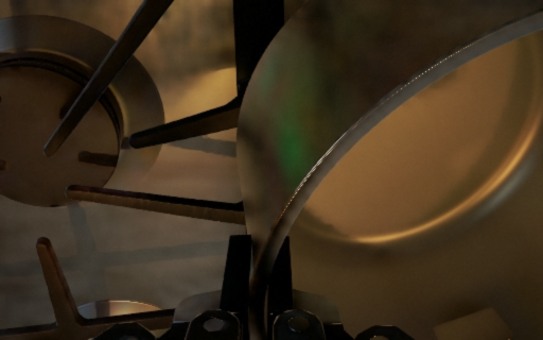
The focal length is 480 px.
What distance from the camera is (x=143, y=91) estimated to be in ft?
1.008

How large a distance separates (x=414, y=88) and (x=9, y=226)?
34.1 cm

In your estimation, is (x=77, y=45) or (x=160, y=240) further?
(x=160, y=240)

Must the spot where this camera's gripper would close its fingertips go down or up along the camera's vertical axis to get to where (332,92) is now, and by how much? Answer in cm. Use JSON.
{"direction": "up", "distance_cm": 4.9}

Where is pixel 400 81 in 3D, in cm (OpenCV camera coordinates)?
(2.8, -2.0, 10.7)

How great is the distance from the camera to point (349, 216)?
25.4 centimetres

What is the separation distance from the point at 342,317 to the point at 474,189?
0.105 m

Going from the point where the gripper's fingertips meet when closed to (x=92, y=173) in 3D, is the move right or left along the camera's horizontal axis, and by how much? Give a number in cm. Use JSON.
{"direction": "left", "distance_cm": 10.6}

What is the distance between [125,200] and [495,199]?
0.201 meters

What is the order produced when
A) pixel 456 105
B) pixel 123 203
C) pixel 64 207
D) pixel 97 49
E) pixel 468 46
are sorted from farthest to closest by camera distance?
pixel 64 207 → pixel 97 49 → pixel 123 203 → pixel 456 105 → pixel 468 46

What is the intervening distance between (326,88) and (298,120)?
11mm

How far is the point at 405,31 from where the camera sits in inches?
4.76

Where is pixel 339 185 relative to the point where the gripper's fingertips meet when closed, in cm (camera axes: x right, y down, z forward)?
(3.8, -2.2, 8.4)

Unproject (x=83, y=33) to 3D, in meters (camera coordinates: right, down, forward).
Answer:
(-0.111, -0.080, 0.285)

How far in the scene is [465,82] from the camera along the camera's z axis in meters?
0.222

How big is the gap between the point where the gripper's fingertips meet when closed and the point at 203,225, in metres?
0.225

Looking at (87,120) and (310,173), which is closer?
(310,173)

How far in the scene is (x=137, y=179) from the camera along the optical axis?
0.343 meters

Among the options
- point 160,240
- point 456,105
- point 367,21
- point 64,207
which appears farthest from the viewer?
point 160,240

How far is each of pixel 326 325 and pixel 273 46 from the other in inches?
4.09

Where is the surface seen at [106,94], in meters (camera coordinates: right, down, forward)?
(-0.098, -0.045, 0.288)

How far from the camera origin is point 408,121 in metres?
0.228

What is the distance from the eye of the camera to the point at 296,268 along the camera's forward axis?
0.227 metres

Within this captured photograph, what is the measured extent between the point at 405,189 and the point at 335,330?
14.9 centimetres

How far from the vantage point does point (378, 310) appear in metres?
0.232

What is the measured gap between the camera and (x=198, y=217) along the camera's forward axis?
0.912ft

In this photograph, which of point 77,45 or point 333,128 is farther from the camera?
point 77,45
